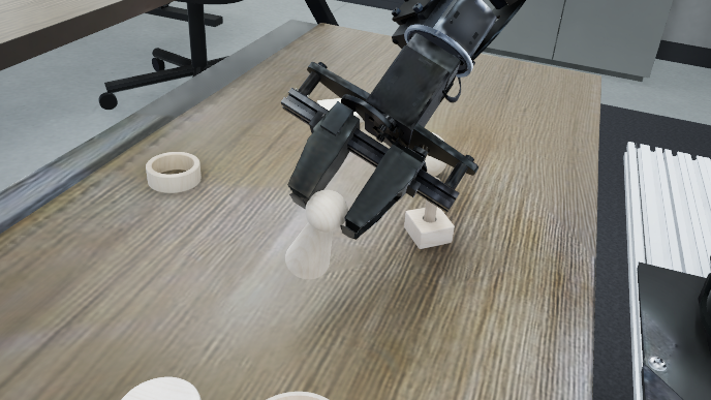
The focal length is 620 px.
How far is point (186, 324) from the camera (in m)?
0.37
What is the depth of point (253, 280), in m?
0.41
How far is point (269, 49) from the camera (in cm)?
79.4
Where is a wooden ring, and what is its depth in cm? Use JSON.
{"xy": [179, 179], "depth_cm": 48.6}
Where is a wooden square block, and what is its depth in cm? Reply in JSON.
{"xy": [443, 235], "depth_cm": 46.5}
